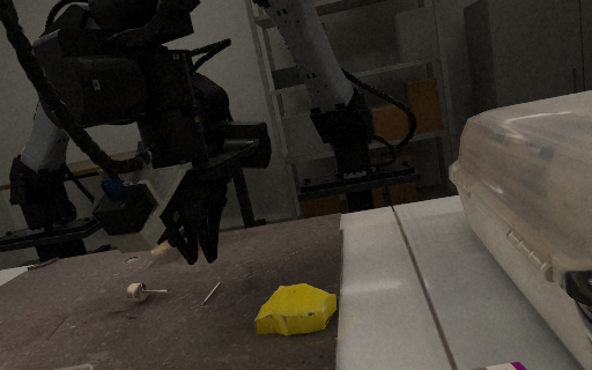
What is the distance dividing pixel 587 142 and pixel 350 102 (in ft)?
1.50

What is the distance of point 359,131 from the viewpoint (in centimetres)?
70.6

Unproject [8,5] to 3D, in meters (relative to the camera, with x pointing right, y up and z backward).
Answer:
(-0.161, 0.100, -0.239)

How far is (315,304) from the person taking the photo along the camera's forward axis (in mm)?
349

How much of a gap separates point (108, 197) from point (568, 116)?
35.9cm

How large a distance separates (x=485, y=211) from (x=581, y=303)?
0.441ft

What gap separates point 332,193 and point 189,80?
391mm

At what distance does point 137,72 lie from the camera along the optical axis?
1.135 ft

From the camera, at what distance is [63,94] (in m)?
0.32

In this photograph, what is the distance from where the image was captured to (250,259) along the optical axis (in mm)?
526

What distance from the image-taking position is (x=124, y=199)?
0.32 metres

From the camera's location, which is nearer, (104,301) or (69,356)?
(69,356)

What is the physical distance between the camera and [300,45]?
2.023 feet

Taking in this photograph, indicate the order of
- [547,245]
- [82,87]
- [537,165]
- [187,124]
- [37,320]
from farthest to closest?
[37,320] > [187,124] > [82,87] > [537,165] > [547,245]

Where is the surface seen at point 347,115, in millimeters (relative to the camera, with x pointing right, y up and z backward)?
(81, 110, -674)

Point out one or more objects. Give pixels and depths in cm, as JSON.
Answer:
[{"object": "yellow sponge", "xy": [304, 303], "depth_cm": 35.0}, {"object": "felt polishing wheel", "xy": [134, 289], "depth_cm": 46.4}]

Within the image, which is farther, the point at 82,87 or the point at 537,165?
the point at 82,87

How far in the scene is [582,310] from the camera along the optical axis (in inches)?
8.70
